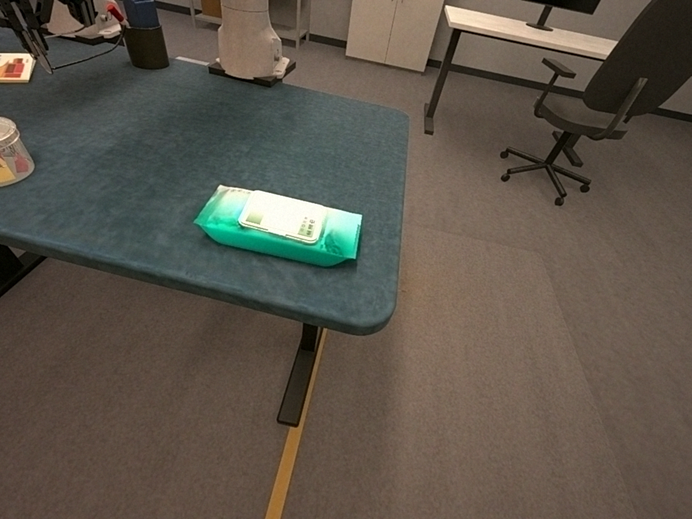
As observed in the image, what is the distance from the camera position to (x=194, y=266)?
41.1cm

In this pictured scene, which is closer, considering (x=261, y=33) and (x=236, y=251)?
(x=236, y=251)

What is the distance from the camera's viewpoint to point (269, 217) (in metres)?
0.43

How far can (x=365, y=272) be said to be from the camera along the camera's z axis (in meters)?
0.45

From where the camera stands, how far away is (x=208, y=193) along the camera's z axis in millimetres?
515

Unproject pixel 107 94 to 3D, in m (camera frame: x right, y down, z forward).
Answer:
(-0.509, -0.351, 0.695)

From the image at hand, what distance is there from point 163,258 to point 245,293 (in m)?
0.12

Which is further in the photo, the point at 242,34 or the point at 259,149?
the point at 242,34

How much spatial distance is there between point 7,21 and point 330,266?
63.4 cm

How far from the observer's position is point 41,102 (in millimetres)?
635

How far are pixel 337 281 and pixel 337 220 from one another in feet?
0.29

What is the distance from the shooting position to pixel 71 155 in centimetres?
53.2

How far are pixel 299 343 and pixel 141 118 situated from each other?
806 mm

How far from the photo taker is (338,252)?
420 millimetres

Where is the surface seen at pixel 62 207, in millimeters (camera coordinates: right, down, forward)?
(-391, -72, 450)

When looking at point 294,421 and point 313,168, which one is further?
point 294,421

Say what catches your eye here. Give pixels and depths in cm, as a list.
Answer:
- black round pen holder (147, 55): 79.7 cm
- eyeglasses (42, 59): 55.3 cm

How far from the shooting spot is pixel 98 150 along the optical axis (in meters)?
0.55
